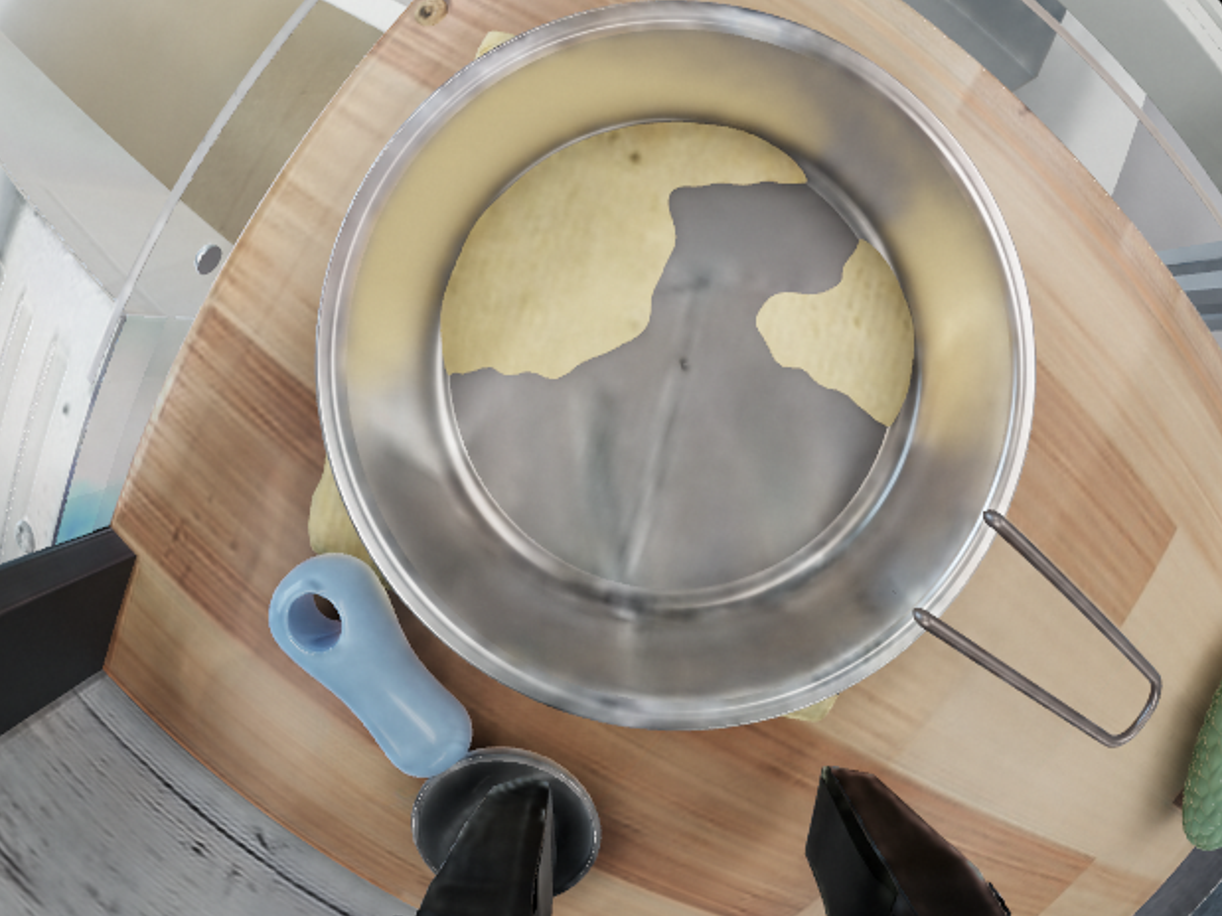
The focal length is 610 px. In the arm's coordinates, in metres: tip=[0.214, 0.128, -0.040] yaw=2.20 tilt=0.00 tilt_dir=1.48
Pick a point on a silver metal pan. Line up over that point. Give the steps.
Silver metal pan: at (532, 534)
Where the gripper would land: (679, 785)
Gap right in the picture ≈ -0.028 m
Gap up in the picture ≈ 0.060 m
Picture right, in the arm's axes = (cos(yaw), sin(yaw)) = (cos(2.20), sin(2.20)) = (-0.589, 0.808)
Picture up, in the arm's axes = (-sin(yaw), cos(yaw)) = (-0.808, -0.589)
Move = gap right · picture right + gap up · picture up = -0.028 · (-0.589, 0.808) + 0.060 · (-0.808, -0.589) = (-0.032, -0.058) m
Goal = tip + move = (0.214, 0.128) + (-0.032, -0.058) = (0.182, 0.070) m
Distance to move = √((-0.032)² + (-0.058)²) = 0.066 m
Lined up to begin with (within 0.02 m)? 0.066 ≥ 0.02, so no
